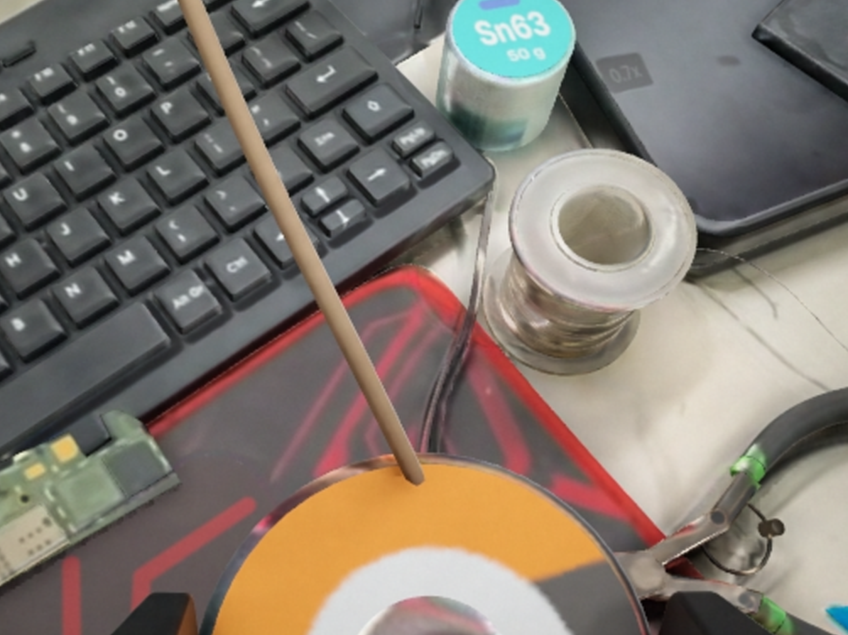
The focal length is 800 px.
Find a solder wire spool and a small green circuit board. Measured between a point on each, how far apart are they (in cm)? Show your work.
Solder wire spool: pixel (598, 225), depth ≈ 23.0 cm
Small green circuit board: pixel (71, 505), depth ≈ 22.0 cm
Gap in the image plane ≈ 16.7 cm
Depth gap = 23.0 - 22.0 = 1.0 cm
Total distance = sqrt(gap in the image plane^2 + depth gap^2) = sqrt(16.7^2 + 1.0^2) = 16.7 cm
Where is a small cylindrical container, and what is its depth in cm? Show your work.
Pixel: (519, 37)
Edge pixels: (442, 46), (560, 85)
Size in the image = sqrt((560 - 442)^2 + (85 - 46)^2) = 124 px
Physical size ≈ 3.9 cm
Depth = focal length * physical size / size in the image = 800 * 3.9 / 124 = 25.2 cm
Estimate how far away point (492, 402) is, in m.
0.23
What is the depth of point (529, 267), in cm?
20.6
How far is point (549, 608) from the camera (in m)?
0.08
